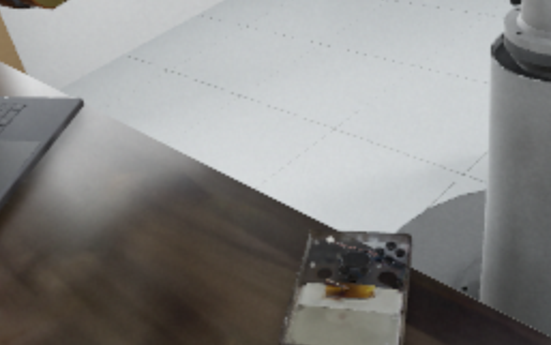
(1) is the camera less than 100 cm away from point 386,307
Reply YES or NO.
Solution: YES
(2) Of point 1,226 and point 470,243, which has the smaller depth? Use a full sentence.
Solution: Between point 1,226 and point 470,243, the one that comes first in depth is point 1,226.
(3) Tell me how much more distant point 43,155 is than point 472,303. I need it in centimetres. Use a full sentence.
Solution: The depth offset of point 43,155 relative to point 472,303 is 26.8 cm.
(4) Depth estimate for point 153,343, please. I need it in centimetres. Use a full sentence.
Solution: Point 153,343 has a depth from the camera of 49.1 cm.
